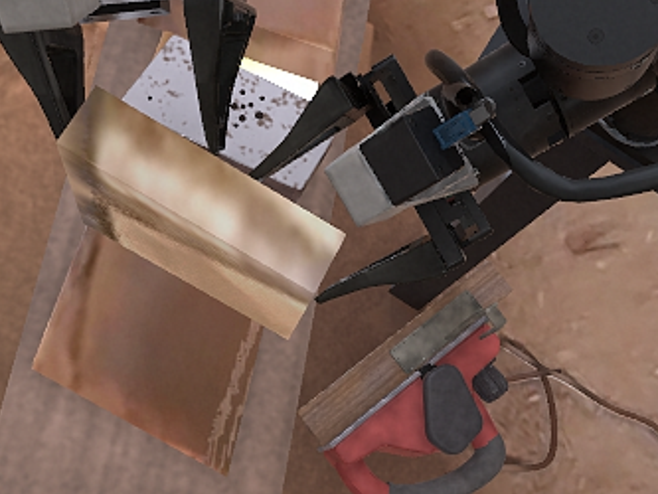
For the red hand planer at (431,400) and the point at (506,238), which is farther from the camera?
the red hand planer at (431,400)
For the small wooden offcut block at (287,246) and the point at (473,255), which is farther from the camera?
the point at (473,255)
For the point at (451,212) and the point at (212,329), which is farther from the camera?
the point at (212,329)
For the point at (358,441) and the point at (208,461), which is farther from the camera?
the point at (358,441)
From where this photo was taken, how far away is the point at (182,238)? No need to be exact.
0.42 metres
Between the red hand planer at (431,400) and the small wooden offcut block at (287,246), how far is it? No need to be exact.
0.66 metres
